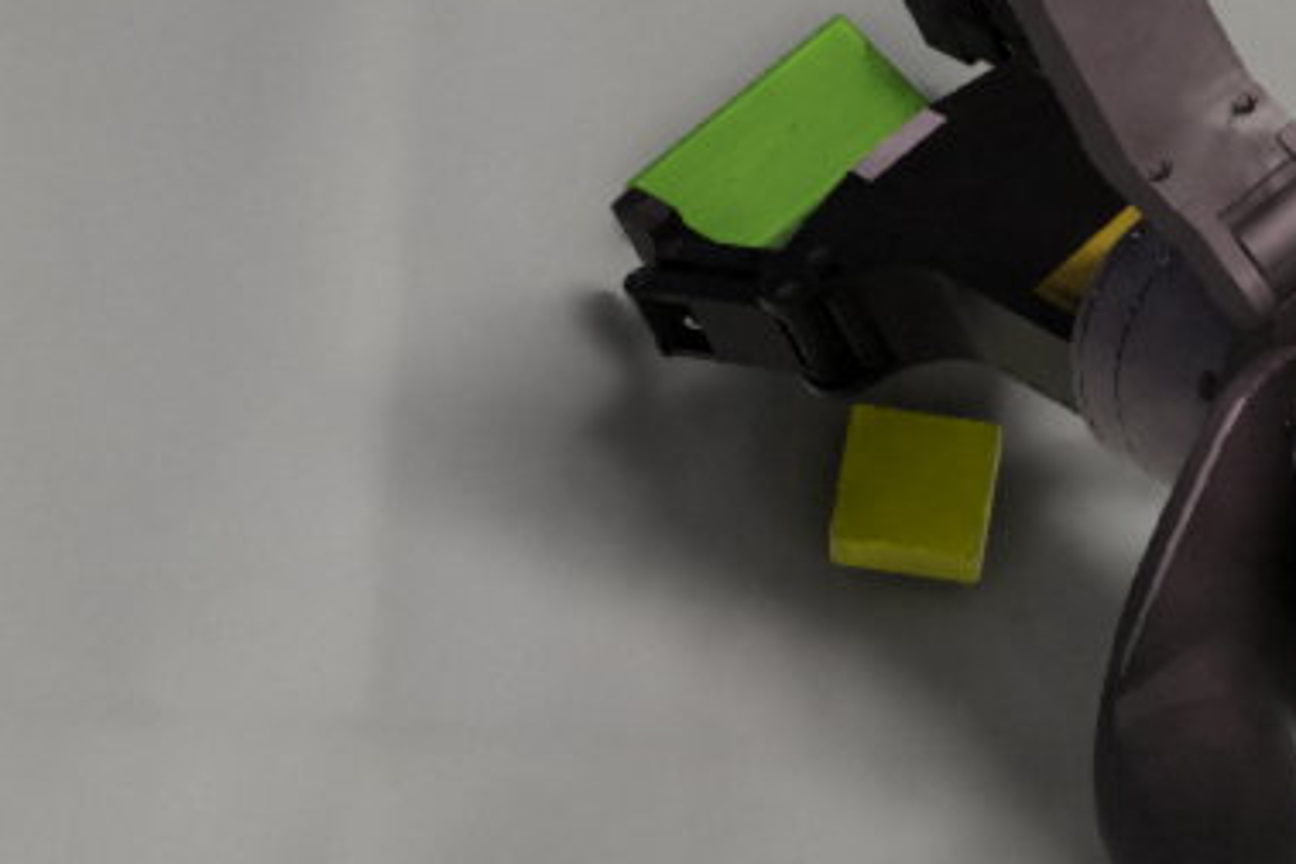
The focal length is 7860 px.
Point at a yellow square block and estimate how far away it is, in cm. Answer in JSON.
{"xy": [937, 526], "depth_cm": 158.7}
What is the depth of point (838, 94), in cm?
162.8
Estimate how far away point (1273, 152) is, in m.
1.412
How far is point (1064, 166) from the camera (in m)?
1.524
